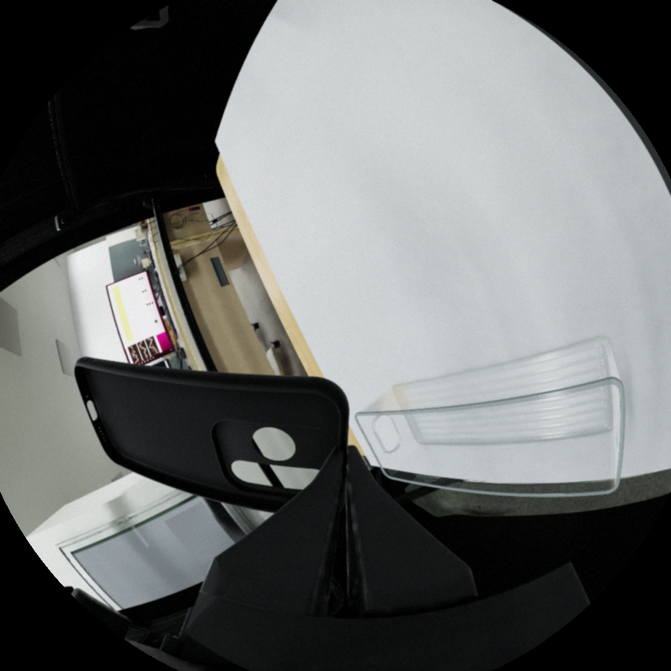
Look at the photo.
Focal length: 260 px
the point at (113, 408) camera range = 10.8 centimetres
measured depth of the black phone case at (207, 421) = 10.3 centimetres
lens-to-point at (459, 115) distance = 13.5 centimetres
more remote of the point at (245, 177) and the clear plastic bin at (519, 411) = The point at (245, 177)
Distance (the black phone case at (207, 421), the clear plastic bin at (519, 411)) = 25.2 centimetres
